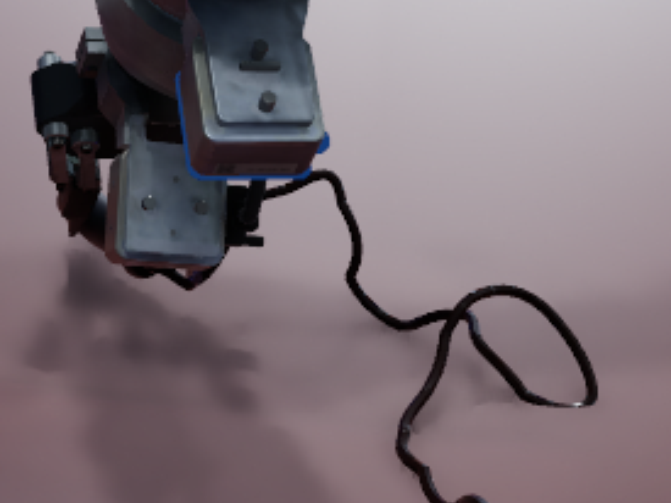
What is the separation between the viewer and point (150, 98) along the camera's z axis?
745mm

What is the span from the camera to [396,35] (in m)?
1.587

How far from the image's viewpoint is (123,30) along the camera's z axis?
700 mm

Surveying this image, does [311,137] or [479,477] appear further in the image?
[479,477]

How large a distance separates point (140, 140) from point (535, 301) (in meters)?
0.174

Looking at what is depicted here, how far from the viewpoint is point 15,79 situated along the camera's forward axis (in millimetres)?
1279

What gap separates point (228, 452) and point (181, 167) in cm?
11.2

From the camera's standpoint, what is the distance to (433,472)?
0.699m

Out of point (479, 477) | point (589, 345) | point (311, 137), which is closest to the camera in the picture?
point (311, 137)

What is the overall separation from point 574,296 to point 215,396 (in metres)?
0.238

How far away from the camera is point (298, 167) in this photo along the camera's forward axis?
0.665m

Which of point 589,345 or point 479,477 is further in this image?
point 589,345

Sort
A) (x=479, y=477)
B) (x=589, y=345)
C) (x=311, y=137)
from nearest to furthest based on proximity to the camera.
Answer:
(x=311, y=137) < (x=479, y=477) < (x=589, y=345)

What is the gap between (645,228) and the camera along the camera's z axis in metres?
1.065

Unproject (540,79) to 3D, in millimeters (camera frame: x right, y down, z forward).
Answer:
(150, -126, 1460)

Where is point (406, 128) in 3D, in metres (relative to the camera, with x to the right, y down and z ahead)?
(0.044, -0.077, 1.251)

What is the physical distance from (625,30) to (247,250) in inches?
33.60

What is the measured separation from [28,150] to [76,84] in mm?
338

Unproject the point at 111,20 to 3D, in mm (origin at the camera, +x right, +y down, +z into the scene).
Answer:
(-80, -82, 704)

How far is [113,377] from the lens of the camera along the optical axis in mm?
760

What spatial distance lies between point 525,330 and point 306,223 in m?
0.175

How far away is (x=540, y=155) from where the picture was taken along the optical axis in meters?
1.213
